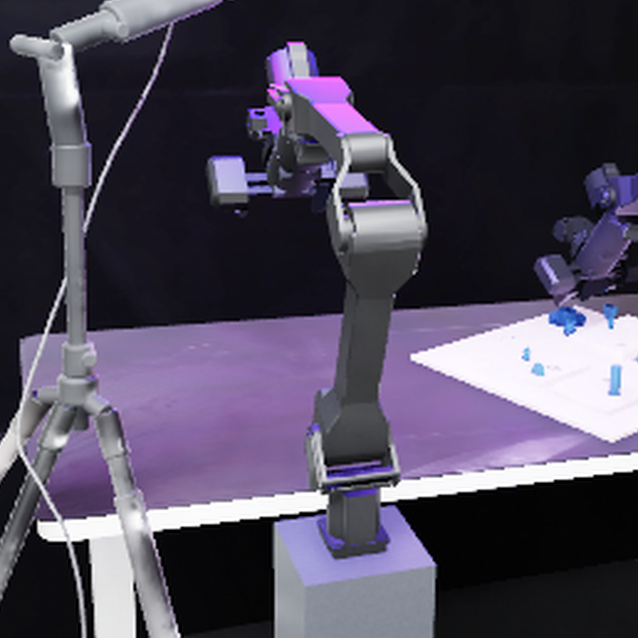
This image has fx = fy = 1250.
Report the depth value at the spot at pixel 223,510.
It's about 1.45 metres away.
Estimate the true distance between the spot at pixel 424,456 and the light stand seen at 72,389.
roughly 0.44 metres
Tell me how far into the scene the spot at pixel 157,520 sits, measured from the camera.
The depth is 1.44 metres.
Which is closer to the camera if you compare the spot at pixel 579,260 and the light stand seen at 72,389?
The light stand seen at 72,389, I think.
Give the depth of the white task board seen at 607,419 relative to the camera.
It's roughly 1.64 metres from the lens.
Nearer to camera: the spot at pixel 134,515, or the spot at pixel 456,310?
Looks like the spot at pixel 134,515.
